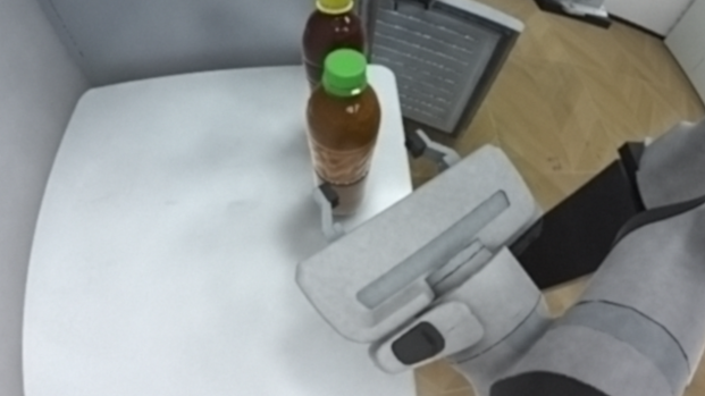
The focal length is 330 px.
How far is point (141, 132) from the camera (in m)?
0.406
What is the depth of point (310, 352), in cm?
31.5
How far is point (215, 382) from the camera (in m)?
0.281
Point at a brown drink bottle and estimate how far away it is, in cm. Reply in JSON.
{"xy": [350, 131], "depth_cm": 23.9}
